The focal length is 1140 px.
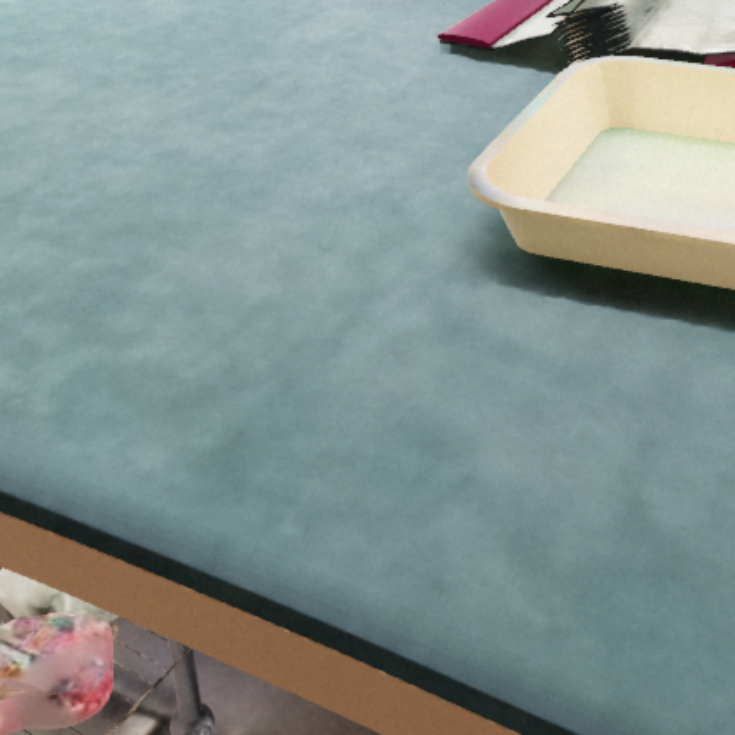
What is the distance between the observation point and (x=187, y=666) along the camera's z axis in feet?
3.458

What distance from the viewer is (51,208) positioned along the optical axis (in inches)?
15.95

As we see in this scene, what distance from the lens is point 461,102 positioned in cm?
45.2

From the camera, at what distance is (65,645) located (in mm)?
975

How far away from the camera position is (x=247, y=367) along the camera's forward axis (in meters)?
0.319

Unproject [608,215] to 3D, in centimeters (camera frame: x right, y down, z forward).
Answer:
(6.8, -4.3, 31.4)

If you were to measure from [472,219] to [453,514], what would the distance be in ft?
0.448

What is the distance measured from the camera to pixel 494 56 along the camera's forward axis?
0.489m

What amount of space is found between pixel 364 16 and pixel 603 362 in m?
0.301

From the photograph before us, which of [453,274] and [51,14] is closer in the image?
[453,274]

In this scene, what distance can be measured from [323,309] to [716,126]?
0.543 feet

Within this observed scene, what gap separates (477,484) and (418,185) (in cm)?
15.4

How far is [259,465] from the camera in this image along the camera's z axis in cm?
28.6

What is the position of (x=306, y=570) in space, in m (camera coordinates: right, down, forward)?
(-0.012, 0.042, 0.257)

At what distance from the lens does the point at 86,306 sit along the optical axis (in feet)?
1.154

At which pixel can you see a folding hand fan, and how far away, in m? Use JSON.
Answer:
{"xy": [629, 0], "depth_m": 0.453}
